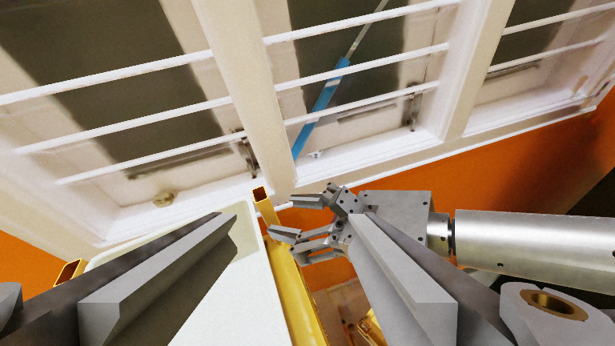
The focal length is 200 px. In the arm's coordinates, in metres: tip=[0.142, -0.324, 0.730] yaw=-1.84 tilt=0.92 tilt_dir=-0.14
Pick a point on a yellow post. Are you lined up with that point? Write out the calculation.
Yellow post: at (266, 206)
Spot straight below the gripper: below the image
Gap right in the image ≈ -0.083 m
Gap up in the image ≈ 0.146 m
Image right, in the arm's axes = (cos(yaw), sin(yaw)) = (cos(-1.84), sin(-1.84)) = (-0.266, -0.964)
Image up, in the arm's axes = (-sin(yaw), cos(yaw)) = (0.964, -0.266)
Move = gap right · image right + gap up · image up = -0.083 · (-0.266, -0.964) + 0.146 · (0.964, -0.266) = (0.163, 0.041) m
New position = tip + move = (0.142, -0.324) + (0.163, 0.041) = (0.305, -0.283) m
Length of the move = √(0.163² + 0.041²) = 0.168 m
Lined up (within 0.02 m)? 0.168 ≥ 0.02, so no
